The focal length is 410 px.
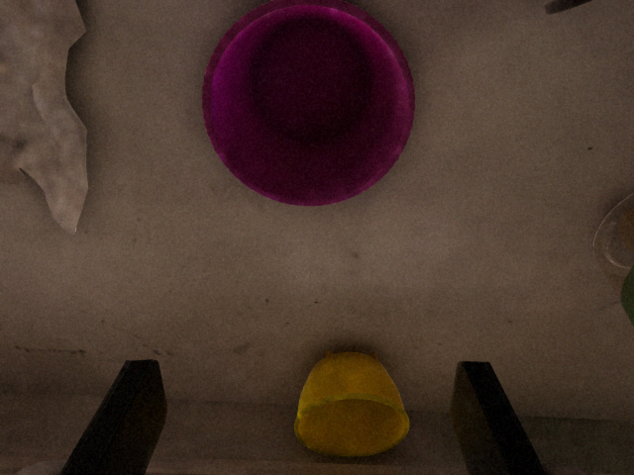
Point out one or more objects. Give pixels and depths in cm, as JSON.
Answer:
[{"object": "purple cup", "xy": [300, 130], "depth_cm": 15.2}, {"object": "yellow cup", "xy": [357, 413], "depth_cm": 24.5}]

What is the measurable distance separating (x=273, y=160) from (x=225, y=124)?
0.022 meters

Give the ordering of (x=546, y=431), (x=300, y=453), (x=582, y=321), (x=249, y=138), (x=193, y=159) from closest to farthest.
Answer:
(x=249, y=138), (x=193, y=159), (x=582, y=321), (x=300, y=453), (x=546, y=431)

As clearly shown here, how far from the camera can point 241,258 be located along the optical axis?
19.3 cm

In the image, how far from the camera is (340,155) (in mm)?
146

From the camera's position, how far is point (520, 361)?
0.238m

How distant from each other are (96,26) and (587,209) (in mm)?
200

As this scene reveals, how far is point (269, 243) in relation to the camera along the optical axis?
0.187 m

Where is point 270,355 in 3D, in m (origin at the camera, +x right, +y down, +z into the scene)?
(-0.026, 0.067, 0.234)

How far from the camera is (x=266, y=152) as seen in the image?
0.470ft

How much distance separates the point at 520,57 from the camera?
0.141 meters

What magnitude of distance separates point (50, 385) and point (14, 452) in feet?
0.154

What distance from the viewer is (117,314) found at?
21.4 centimetres

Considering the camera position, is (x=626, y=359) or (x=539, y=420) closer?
(x=626, y=359)

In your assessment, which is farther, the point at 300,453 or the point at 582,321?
the point at 300,453

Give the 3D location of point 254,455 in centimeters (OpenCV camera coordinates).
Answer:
(-3.6, 12.4, 23.6)

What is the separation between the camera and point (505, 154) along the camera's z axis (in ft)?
0.531

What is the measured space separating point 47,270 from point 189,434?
0.122m
